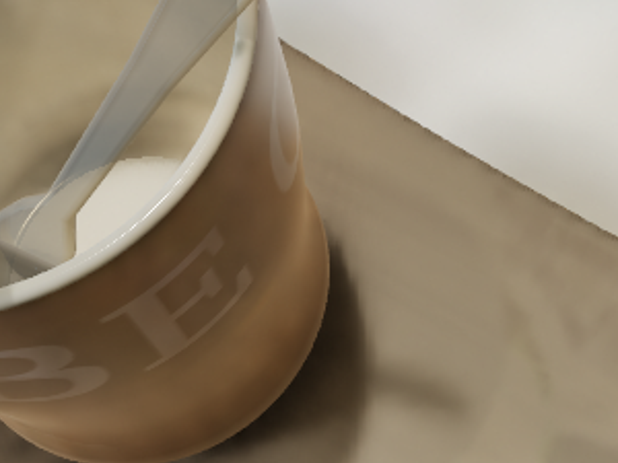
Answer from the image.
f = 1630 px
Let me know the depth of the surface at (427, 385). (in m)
Approximately 0.348 meters.
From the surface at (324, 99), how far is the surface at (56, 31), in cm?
Roughly 7.0 centimeters.
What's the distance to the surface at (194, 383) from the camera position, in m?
Maybe 0.300 meters.
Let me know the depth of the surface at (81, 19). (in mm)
Roughly 326 millimeters from the viewpoint.
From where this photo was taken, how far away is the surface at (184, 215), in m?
Maybe 0.235 meters.
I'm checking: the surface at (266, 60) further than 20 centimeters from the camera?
yes
